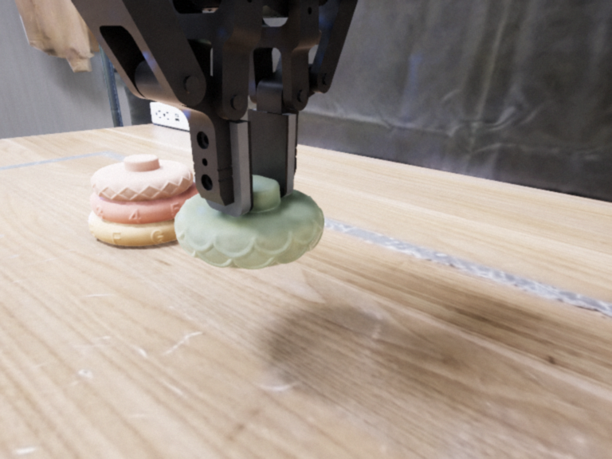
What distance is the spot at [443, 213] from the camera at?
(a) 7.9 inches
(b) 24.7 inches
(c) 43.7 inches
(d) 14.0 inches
d
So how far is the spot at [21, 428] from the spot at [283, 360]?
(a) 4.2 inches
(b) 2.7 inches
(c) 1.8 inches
a
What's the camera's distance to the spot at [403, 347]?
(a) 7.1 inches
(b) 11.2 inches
a
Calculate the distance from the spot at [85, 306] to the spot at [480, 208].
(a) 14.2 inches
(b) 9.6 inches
a
